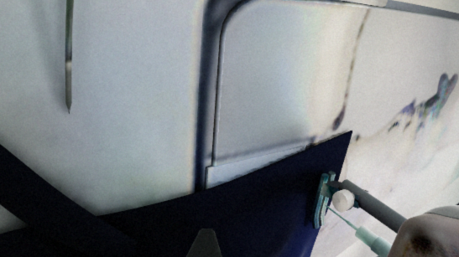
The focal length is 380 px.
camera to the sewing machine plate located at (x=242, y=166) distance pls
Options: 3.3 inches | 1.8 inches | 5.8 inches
5.8 inches
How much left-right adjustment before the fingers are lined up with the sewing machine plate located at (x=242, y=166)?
right by 0.5 inches
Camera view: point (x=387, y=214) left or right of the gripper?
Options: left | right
right
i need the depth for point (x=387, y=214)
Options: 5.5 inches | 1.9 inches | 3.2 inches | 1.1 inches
5.5 inches
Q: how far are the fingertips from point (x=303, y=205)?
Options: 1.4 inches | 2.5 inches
2.5 inches
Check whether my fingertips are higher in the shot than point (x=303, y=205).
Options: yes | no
no
